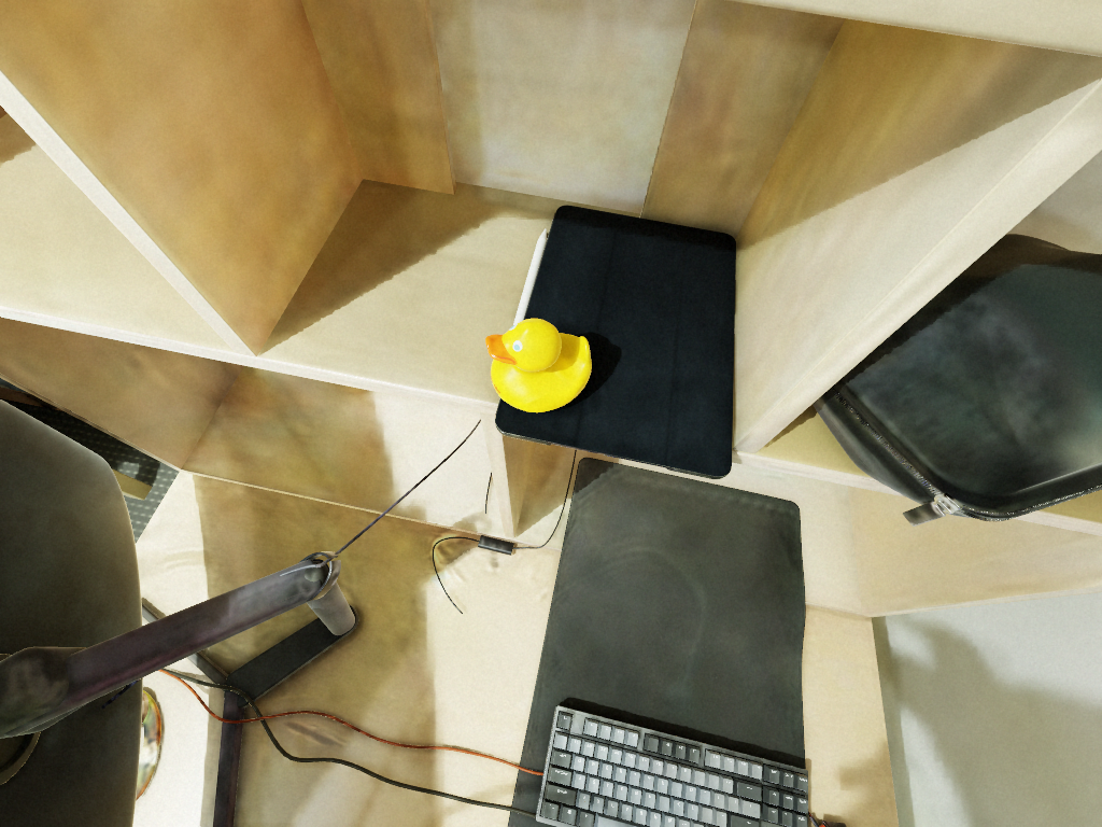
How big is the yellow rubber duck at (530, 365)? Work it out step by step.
True size ≈ 7.2 cm
Endpoints: (490, 372), (590, 357)
Size in pixels = √((590 - 490)² + (372 - 357)²) = 101 px
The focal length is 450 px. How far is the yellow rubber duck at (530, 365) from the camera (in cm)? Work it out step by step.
Depth = focal length · true size / size in pixels = 450 · 7.2 / 101 = 32.1 cm
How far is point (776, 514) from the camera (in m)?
0.806
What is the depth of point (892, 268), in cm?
19.5
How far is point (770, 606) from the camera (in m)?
0.732
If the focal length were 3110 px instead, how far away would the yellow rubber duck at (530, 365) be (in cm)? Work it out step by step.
Depth = focal length · true size / size in pixels = 3110 · 7.2 / 101 = 221.7 cm
